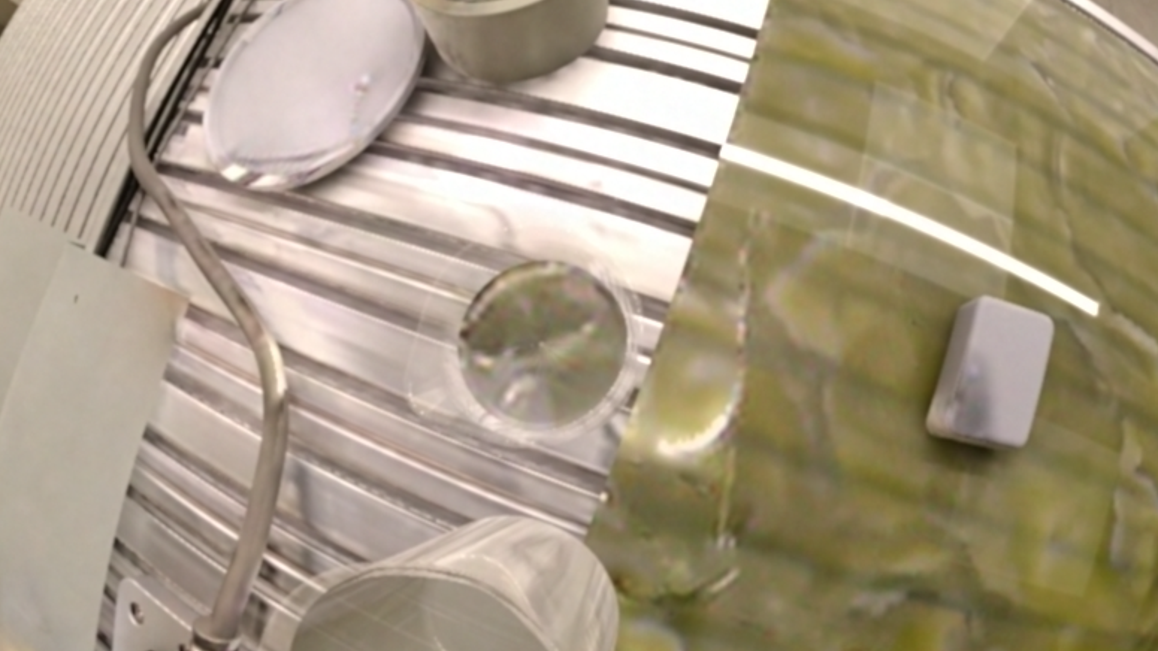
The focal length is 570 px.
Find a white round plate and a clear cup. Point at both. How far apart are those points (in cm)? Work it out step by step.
White round plate: at (266, 129), depth ≈ 27.3 cm
Clear cup: at (571, 320), depth ≈ 19.0 cm
Difference in the image plane ≈ 21.3 cm
Depth difference = 27.3 - 19.0 = 8.3 cm
Total distance = √(difference in the image plane² + depth difference²) = √(21.3² + 8.3²) = 22.9 cm
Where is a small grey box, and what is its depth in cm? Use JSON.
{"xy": [980, 397], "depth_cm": 20.0}
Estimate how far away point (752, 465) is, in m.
0.231
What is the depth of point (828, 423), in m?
0.230
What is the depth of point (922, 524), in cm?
21.8
